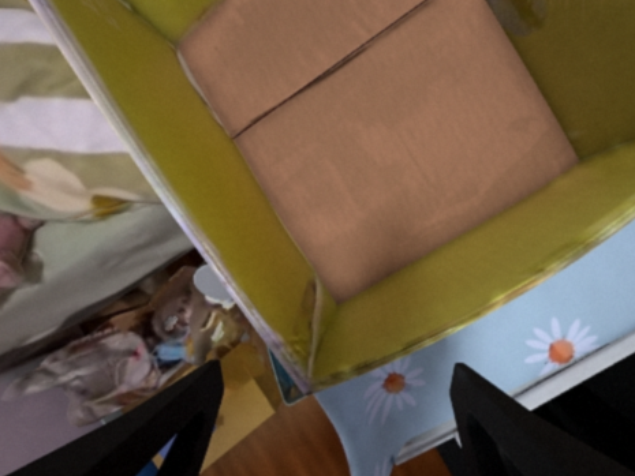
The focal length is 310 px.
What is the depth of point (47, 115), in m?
0.412
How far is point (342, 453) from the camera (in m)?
1.088
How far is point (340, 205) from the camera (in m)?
0.263
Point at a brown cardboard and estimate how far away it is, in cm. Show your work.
Pixel: (380, 87)
Edges: (252, 171), (499, 23)
Span in pixels = sqrt((499 - 252)**2 + (171 - 23)**2) = 288 px
Physical span ~ 23.1 cm
Distance from the camera = focal length * physical span / span in pixels = 310 * 23.1 / 288 = 24.9 cm
